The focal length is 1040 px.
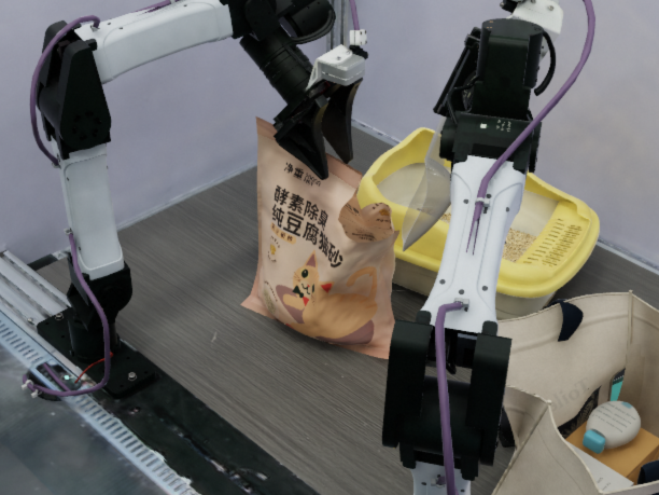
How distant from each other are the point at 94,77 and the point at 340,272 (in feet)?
1.353

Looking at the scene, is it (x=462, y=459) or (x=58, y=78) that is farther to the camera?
(x=58, y=78)

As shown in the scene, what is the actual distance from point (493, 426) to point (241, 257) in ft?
2.993

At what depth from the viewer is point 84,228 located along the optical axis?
1.317 metres

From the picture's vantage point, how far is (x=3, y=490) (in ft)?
4.139

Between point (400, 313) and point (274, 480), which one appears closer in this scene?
point (274, 480)

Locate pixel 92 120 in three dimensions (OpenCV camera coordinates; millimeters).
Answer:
(-279, -149, 1222)

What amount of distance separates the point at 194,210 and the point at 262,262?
0.275m

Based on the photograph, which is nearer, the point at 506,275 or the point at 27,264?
the point at 506,275

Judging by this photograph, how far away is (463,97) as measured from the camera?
106.2 centimetres

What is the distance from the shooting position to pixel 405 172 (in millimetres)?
1759

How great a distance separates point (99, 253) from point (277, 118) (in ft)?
0.949

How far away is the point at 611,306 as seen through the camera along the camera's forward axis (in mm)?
1183

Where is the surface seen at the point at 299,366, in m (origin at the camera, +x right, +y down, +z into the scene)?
(-0.042, 0.166, 1.459)

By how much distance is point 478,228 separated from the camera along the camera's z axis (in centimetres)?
85.7

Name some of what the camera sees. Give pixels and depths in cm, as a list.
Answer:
- pink plastic bag (298, 274): 145.7 cm

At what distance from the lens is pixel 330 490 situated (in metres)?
1.274

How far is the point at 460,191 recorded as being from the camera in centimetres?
88.4
